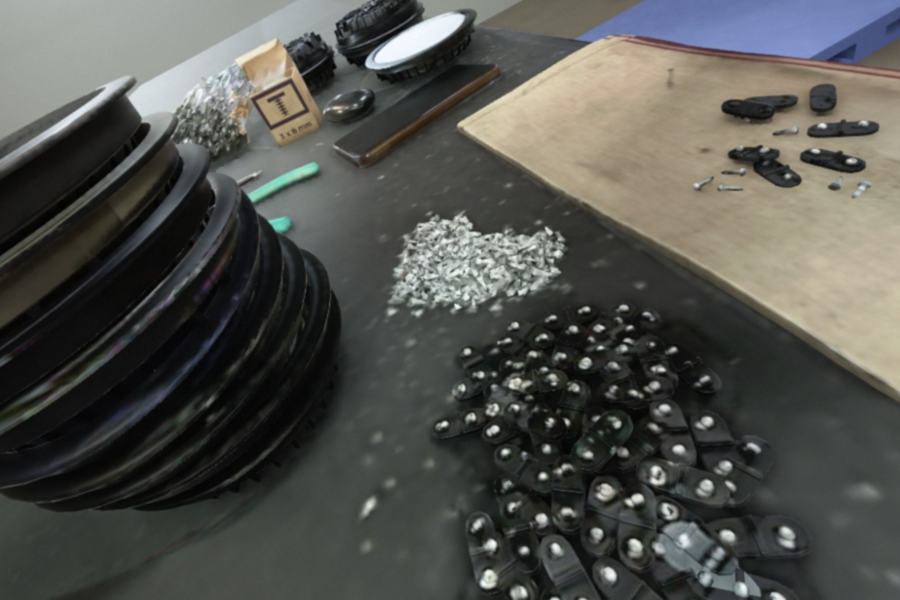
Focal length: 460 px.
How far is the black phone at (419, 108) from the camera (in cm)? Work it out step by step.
Physical span ≈ 16.9 cm
Endpoints: (343, 158), (489, 64)
Span in pixels = √((489 - 343)² + (158 - 64)²) = 174 px
Distance from the camera = focal length · physical span / span in pixels = 460 · 16.9 / 174 = 44.7 cm
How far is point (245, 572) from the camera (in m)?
0.18
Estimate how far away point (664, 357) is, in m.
0.17
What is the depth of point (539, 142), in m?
0.31
